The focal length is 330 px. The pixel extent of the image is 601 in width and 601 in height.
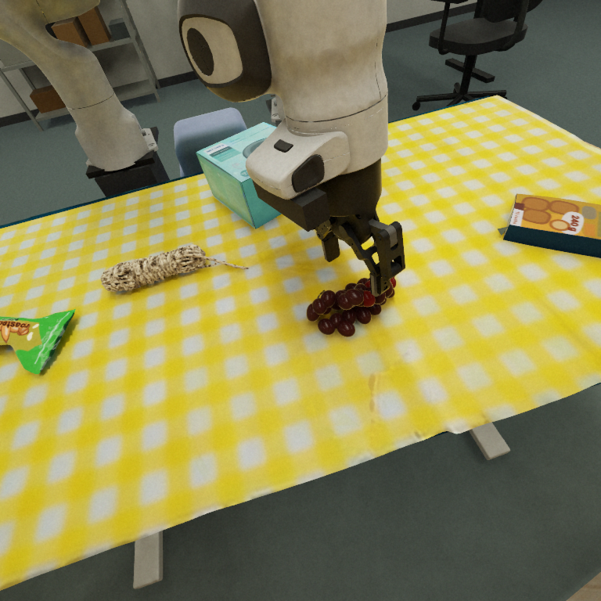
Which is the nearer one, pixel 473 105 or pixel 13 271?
pixel 13 271

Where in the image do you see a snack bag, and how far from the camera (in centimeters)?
[31, 350], 46.3 centimeters

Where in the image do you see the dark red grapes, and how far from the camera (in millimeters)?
(348, 296), 410 millimeters

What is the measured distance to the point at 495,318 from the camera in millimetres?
425

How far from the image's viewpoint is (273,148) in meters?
0.283

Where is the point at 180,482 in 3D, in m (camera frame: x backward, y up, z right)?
(-0.349, -0.193, -0.127)

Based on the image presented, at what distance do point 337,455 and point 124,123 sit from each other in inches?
34.34

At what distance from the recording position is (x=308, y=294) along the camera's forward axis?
0.492m

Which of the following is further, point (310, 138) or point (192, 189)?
point (192, 189)

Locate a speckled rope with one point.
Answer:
(125, 273)

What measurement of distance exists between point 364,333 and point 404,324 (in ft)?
0.179

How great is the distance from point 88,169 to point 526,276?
3.222 feet

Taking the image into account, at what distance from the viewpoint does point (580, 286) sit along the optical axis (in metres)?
0.438

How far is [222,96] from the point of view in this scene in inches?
11.77

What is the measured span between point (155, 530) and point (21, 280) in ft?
1.755

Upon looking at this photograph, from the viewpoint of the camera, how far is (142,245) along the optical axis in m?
0.625

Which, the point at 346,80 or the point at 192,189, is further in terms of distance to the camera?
the point at 192,189

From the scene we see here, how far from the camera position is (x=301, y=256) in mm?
547

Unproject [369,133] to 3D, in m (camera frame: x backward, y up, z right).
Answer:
(-0.267, 0.135, 0.056)

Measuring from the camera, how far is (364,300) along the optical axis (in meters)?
0.422
